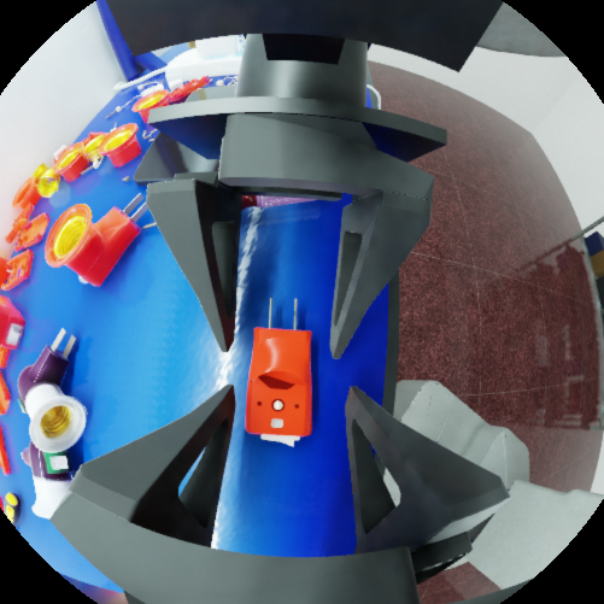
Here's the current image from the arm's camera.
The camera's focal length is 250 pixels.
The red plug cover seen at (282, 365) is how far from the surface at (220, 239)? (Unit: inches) 2.7
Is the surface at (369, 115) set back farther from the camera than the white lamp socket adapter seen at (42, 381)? No.
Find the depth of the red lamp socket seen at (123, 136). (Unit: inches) 6.3
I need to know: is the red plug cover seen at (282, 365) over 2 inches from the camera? Yes.
